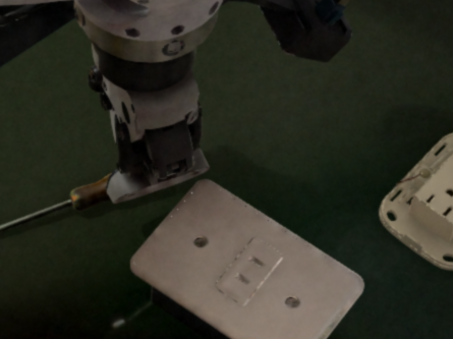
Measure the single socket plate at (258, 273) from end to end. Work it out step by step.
True span: about 11.4 cm
Endpoints: (160, 224), (326, 337)
Span in the image = sqrt((326 - 160)^2 + (337 - 224)^2) = 201 px
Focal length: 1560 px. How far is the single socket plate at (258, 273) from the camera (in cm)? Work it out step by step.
Depth = focal length * true span / span in the image = 1560 * 11.4 / 201 = 88.5 cm
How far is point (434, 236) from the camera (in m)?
0.938
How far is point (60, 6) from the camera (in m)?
1.522
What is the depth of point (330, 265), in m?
0.870
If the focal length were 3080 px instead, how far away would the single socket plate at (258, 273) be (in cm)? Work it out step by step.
Depth = focal length * true span / span in the image = 3080 * 11.4 / 201 = 174.7 cm
